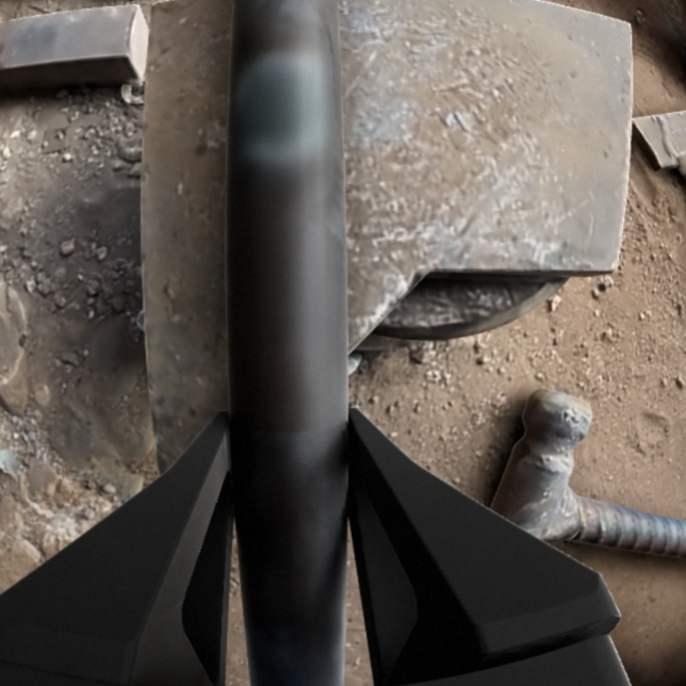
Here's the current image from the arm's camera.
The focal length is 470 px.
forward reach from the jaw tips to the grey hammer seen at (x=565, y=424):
6.0 centimetres
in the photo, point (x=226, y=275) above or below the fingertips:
Above
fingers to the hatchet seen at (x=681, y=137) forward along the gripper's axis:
17.9 centimetres
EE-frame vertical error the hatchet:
Up 7.1 centimetres
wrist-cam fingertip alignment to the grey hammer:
Right 13.8 centimetres, down 6.9 centimetres
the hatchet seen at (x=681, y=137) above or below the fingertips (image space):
Above
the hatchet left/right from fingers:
Right 29.1 centimetres
